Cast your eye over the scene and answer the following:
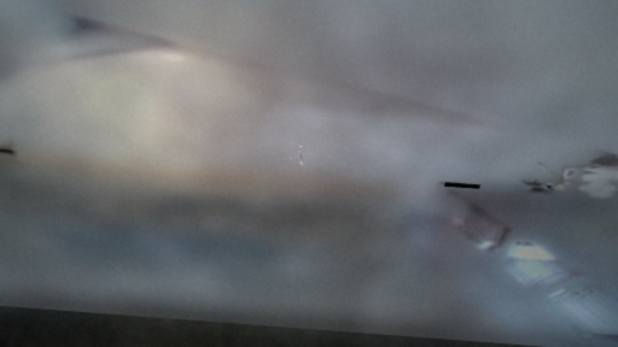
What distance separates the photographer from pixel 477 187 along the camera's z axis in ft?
6.954
